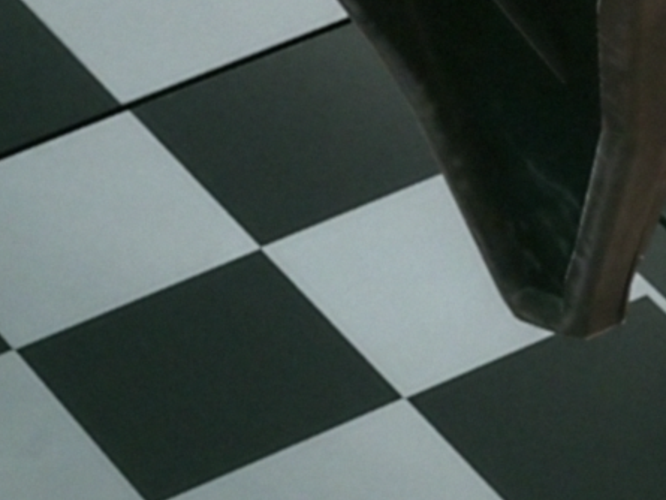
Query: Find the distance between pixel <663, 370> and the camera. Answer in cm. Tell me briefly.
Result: Close to 50.0 cm.
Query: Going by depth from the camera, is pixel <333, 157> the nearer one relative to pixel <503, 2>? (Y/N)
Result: N
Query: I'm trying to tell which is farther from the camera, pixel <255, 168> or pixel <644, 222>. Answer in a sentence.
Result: Pixel <255, 168> lies farther out.
